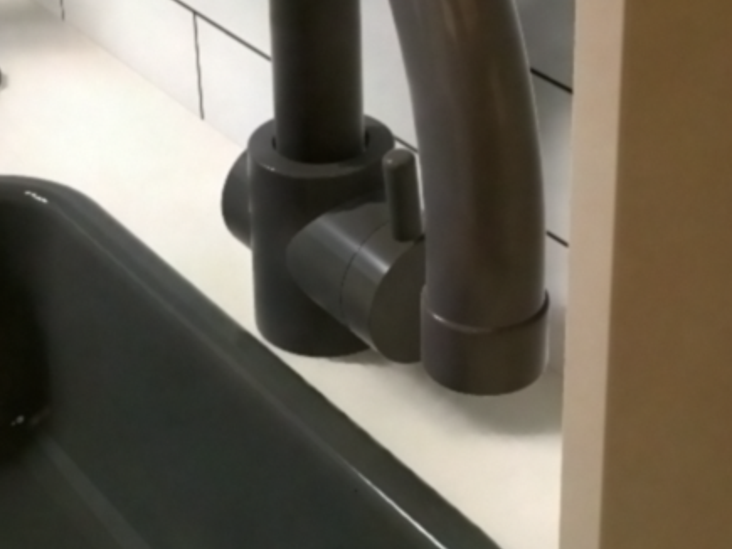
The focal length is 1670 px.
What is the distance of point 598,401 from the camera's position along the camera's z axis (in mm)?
248

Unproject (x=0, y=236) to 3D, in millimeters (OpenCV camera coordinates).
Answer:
(-101, -10, 460)

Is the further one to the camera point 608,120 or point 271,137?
point 271,137

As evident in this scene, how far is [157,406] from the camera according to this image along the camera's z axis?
0.41 metres

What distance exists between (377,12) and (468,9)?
14.3 centimetres

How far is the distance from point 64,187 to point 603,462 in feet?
0.79

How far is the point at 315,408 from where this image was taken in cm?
36.5

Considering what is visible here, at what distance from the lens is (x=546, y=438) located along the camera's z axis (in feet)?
1.19

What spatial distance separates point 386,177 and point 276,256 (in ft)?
0.14

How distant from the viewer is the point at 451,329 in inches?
10.63

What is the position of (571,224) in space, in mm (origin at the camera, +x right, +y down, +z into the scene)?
(29, -7, 239)

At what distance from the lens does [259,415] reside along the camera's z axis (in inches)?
14.73

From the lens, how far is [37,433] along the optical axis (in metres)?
0.47

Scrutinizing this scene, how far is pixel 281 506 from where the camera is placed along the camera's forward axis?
372mm

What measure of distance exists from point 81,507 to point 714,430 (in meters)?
0.22

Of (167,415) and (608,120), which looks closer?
(608,120)

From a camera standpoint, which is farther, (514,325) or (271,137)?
(271,137)
